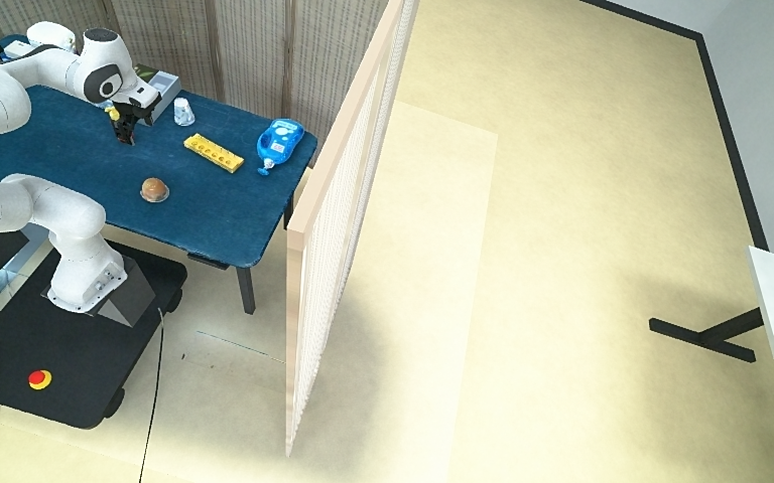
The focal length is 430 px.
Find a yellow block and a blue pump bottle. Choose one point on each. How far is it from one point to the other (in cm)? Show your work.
Yellow block: at (196, 145), depth ≈ 168.5 cm
Blue pump bottle: at (274, 153), depth ≈ 169.6 cm
Difference across the image ≈ 30.5 cm
Depth difference = 169.6 − 168.5 = 1.1 cm
Straight-line distance = √(difference across the image² + depth difference²) = √(30.5² + 1.1²) = 30.5 cm
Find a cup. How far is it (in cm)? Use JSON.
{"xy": [150, 190], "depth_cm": 151.0}
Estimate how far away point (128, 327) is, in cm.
178.0
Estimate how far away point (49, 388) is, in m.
1.612
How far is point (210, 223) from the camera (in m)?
1.543
